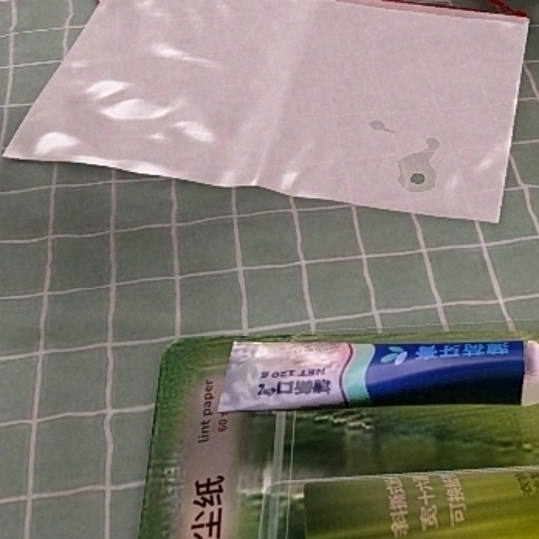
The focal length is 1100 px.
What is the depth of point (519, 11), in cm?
88.6
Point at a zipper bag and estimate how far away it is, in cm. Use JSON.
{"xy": [335, 110], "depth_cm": 79.2}
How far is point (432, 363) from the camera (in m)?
0.549
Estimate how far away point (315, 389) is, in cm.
55.2
